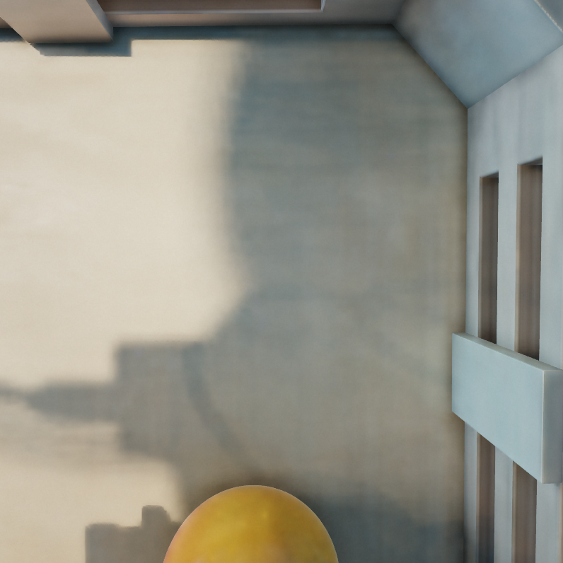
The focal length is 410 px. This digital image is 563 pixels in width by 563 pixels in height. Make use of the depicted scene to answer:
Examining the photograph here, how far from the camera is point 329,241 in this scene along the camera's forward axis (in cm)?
15.1

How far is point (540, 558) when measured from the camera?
0.120 metres

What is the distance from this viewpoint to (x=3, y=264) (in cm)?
14.3

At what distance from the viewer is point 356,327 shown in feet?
0.507

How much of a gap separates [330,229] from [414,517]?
116 mm

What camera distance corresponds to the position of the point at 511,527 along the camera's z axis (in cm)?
13.3

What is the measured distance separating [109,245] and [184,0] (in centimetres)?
8.8

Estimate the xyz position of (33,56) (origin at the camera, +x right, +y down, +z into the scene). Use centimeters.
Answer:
(-8.8, -8.0, 13.9)

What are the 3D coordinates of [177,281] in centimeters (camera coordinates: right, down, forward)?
(-3.9, 0.0, 14.8)

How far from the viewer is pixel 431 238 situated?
15.4 centimetres

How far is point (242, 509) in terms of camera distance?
126 millimetres

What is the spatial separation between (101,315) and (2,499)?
8.0 cm

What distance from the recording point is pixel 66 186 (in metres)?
0.143

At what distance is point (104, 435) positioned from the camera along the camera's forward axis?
0.494 ft

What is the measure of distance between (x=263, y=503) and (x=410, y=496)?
0.213 feet

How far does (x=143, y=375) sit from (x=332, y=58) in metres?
0.135

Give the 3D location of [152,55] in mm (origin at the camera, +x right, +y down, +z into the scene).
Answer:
(-46, -81, 142)

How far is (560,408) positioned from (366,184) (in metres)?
0.090
